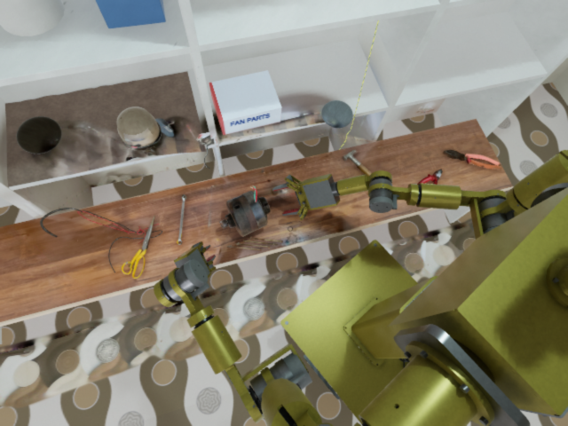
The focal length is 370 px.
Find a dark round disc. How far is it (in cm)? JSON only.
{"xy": [48, 130], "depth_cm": 109.8}
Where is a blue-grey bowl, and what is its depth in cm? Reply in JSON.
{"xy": [335, 111], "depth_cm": 119.9}
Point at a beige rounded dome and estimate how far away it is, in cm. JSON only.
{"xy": [143, 137], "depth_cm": 109.7}
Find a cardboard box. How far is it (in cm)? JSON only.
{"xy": [243, 100], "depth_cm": 115.6}
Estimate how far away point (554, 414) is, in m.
0.448
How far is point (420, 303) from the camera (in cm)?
68.8
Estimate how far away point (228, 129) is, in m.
1.173
